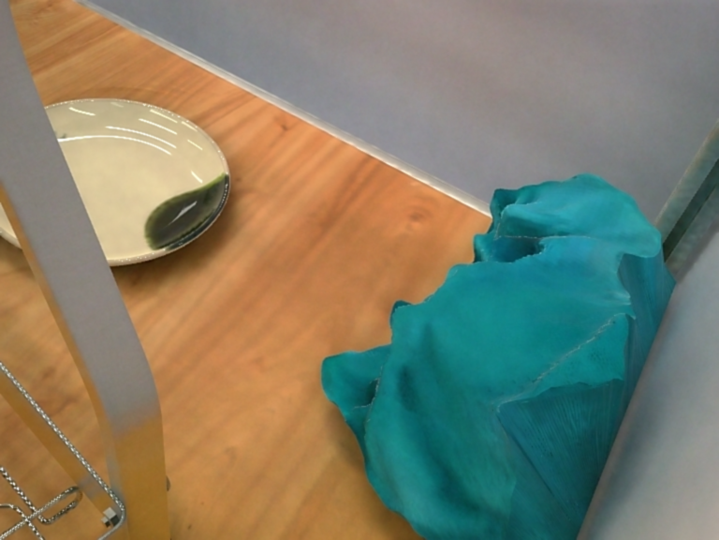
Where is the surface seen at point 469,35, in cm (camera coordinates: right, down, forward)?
(7.9, -16.8, 58.2)

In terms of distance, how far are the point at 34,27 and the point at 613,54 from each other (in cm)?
42.7

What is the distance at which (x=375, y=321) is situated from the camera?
48.6 cm

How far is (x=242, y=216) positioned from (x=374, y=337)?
12.2 centimetres

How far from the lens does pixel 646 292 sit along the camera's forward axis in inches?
18.92

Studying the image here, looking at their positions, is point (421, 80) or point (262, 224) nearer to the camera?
point (262, 224)

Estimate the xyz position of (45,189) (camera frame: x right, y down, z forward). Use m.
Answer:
(-0.090, -0.023, 0.232)

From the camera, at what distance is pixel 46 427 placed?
1.073ft

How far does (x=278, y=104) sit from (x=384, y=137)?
9.8 cm

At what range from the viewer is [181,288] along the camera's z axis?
477 millimetres

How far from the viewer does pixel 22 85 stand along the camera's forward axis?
22.1cm

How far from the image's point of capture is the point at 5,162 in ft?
0.729

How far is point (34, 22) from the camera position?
0.623 meters

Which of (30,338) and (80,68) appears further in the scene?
(80,68)

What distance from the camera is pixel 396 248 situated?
529mm

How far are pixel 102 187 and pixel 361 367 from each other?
0.698ft

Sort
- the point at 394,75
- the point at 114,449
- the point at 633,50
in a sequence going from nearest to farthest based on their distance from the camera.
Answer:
the point at 114,449
the point at 633,50
the point at 394,75
